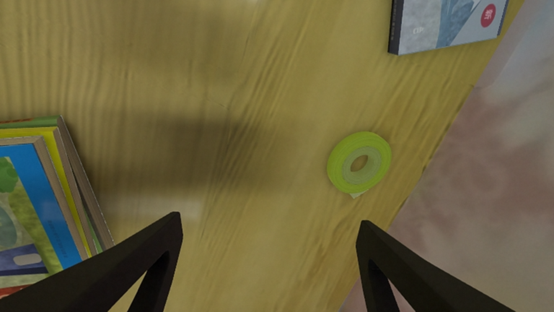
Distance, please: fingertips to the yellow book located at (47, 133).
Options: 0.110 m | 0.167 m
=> 0.167 m
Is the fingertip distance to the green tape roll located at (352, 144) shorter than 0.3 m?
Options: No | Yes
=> Yes
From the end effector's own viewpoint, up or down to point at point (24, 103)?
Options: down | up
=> up
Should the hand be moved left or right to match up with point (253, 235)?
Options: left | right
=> left
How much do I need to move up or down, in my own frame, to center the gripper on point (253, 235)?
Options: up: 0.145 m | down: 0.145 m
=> down: 0.145 m
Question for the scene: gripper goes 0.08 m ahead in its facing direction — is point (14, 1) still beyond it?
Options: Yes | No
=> Yes
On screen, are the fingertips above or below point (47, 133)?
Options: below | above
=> below
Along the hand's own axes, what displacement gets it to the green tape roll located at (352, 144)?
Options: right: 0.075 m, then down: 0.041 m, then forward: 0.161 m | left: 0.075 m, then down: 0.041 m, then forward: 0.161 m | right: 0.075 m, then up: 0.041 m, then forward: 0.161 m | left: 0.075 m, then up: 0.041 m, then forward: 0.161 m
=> right: 0.075 m, then down: 0.041 m, then forward: 0.161 m
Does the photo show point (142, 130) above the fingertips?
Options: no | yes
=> yes
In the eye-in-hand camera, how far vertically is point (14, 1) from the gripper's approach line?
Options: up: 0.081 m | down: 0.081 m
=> up: 0.081 m
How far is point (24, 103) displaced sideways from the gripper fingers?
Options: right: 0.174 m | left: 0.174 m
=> left: 0.174 m
